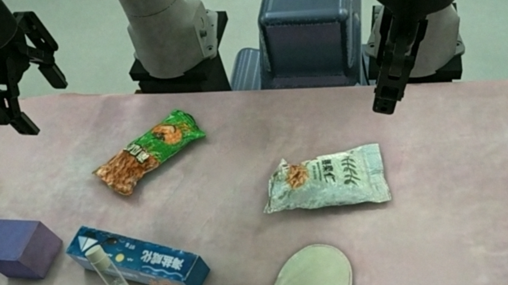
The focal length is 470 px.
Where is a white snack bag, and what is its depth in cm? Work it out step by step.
Position in the image: (314, 188)
Edge pixels: (268, 184), (383, 172)
Span in the image = √((383 - 268)² + (184 - 172)²) = 116 px
Actual span ≈ 18.9 cm
Depth = focal length × actual span / span in the image = 470 × 18.9 / 116 = 76.6 cm
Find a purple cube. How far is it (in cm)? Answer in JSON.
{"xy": [25, 244], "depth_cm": 71.1}
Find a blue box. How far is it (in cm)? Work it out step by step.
Position in the image: (137, 260)
Edge pixels: (70, 243), (205, 277)
Span in the image = √((205 - 70)² + (277 - 243)²) = 139 px
Actual span ≈ 21.5 cm
Depth = focal length × actual span / span in the image = 470 × 21.5 / 139 = 72.7 cm
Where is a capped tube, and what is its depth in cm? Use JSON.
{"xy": [114, 283], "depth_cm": 57.1}
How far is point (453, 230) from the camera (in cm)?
70.0
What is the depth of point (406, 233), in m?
0.708
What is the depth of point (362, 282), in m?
0.674
